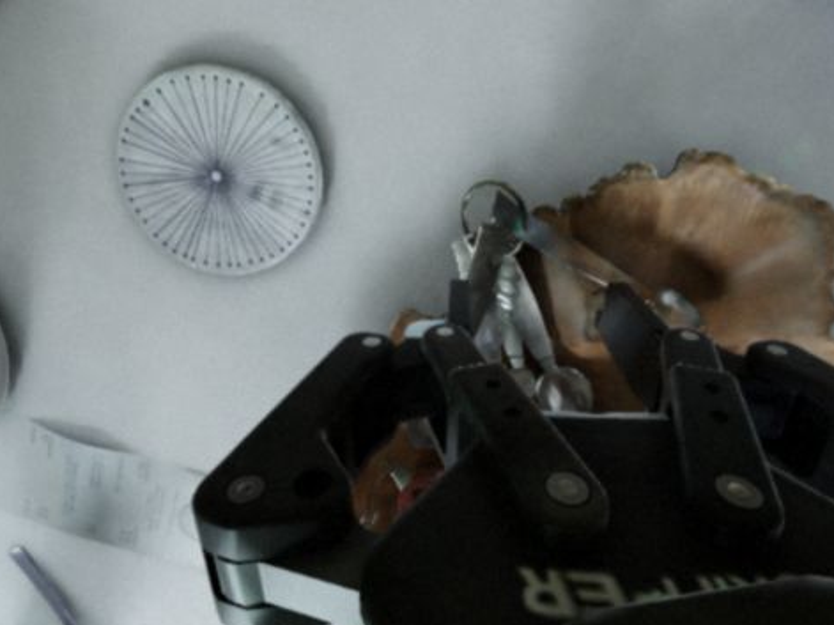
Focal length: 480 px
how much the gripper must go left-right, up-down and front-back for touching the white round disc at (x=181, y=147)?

16 cm left, 4 cm up, 9 cm forward.

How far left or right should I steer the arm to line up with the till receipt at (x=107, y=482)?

25 cm left.

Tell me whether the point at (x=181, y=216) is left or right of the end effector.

Left.

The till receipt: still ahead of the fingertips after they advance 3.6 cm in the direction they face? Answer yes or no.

Yes.

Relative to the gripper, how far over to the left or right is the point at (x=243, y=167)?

13 cm left.

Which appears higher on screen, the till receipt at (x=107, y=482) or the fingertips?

The fingertips.

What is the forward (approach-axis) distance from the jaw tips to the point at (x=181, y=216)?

8 cm.

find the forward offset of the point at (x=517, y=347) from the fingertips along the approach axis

5 cm.

